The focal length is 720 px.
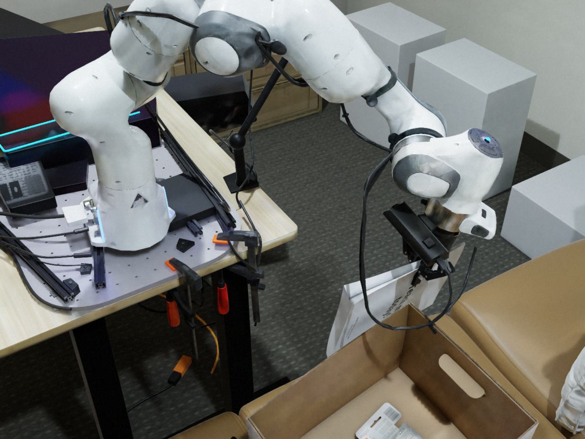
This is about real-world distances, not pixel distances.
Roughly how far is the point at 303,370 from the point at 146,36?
4.493 ft

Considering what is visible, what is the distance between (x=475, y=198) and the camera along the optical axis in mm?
1220

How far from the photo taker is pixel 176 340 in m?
2.32

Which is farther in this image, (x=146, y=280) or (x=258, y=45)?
(x=146, y=280)

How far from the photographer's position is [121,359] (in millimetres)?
2257

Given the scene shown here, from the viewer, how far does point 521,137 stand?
2.81 metres

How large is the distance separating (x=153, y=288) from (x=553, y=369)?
36.19 inches

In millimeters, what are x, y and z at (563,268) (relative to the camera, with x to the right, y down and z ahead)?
(707, 127, 1866)

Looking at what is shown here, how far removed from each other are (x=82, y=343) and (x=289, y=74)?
2.01 m

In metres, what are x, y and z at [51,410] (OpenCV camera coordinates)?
(-0.709, 0.563, 2.107)

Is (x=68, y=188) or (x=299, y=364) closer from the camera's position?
(x=68, y=188)

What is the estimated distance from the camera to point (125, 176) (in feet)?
4.45

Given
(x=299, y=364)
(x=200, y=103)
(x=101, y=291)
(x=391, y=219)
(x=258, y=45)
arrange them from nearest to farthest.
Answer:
(x=258, y=45)
(x=391, y=219)
(x=101, y=291)
(x=200, y=103)
(x=299, y=364)

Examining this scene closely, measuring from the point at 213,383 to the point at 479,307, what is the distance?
86.3cm

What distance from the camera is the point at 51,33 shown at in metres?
2.27

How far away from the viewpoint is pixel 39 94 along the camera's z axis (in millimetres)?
1832

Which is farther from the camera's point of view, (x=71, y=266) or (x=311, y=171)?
(x=311, y=171)

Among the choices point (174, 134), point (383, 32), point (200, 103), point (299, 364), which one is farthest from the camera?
point (383, 32)

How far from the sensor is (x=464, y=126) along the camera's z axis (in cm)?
269.1

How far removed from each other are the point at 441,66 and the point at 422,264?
1.51 metres

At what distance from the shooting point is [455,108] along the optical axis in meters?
2.69

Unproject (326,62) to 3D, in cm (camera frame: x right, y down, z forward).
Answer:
(4.9, -23.0, 105.1)

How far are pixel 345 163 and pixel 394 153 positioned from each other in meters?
1.89
